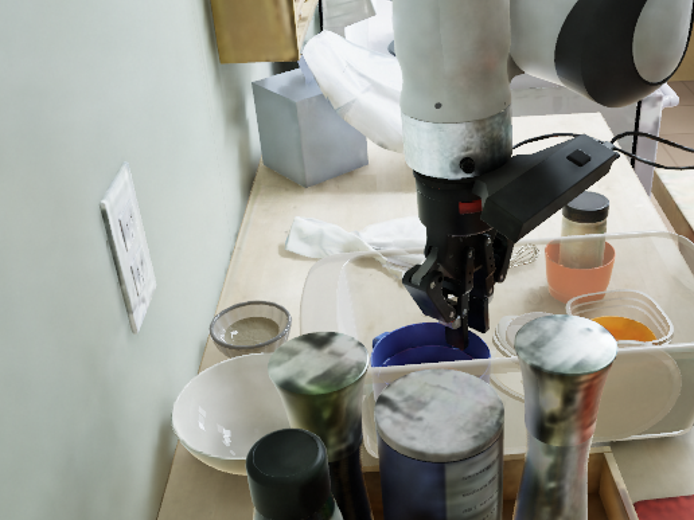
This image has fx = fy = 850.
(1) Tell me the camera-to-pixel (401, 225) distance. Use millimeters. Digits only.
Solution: 1070
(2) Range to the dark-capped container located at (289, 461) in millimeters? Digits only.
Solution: 477
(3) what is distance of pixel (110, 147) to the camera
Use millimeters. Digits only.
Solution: 639
